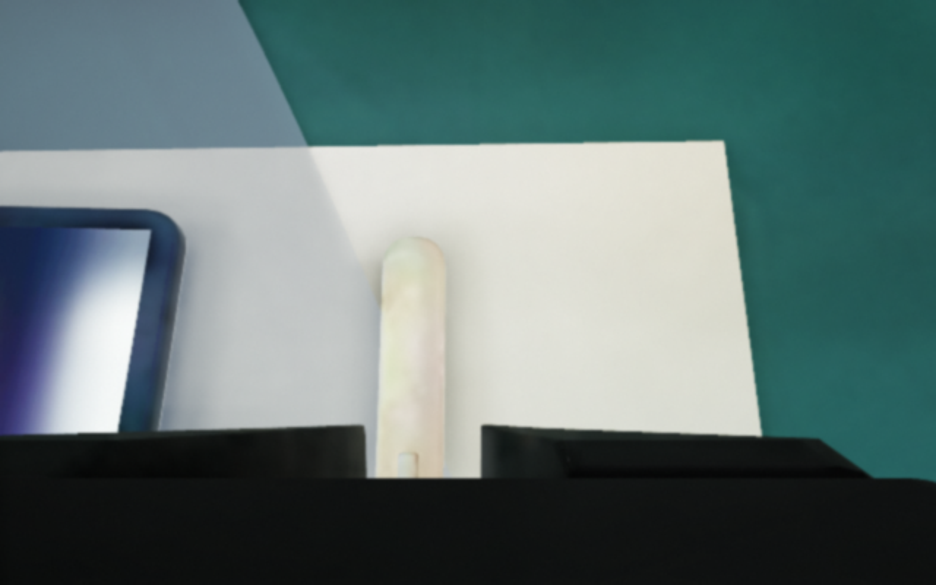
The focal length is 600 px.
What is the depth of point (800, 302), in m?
0.172
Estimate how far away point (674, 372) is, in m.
0.165
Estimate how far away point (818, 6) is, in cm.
19.7
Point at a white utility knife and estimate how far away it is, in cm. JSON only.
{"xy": [404, 392], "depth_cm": 15.3}
